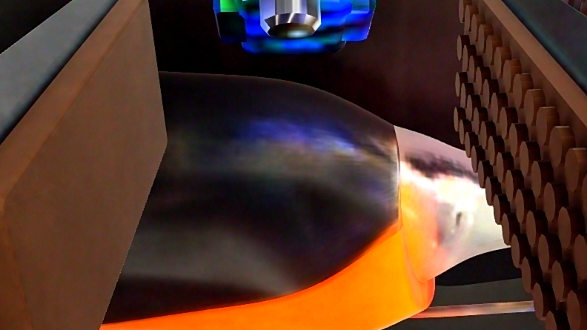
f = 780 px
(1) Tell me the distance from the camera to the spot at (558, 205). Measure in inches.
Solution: 2.4 inches
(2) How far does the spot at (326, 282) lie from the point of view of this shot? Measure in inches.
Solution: 5.5 inches
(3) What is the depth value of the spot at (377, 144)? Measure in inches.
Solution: 5.7 inches
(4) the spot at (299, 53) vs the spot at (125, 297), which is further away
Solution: the spot at (125, 297)
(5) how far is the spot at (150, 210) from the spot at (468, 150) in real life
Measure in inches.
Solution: 2.4 inches
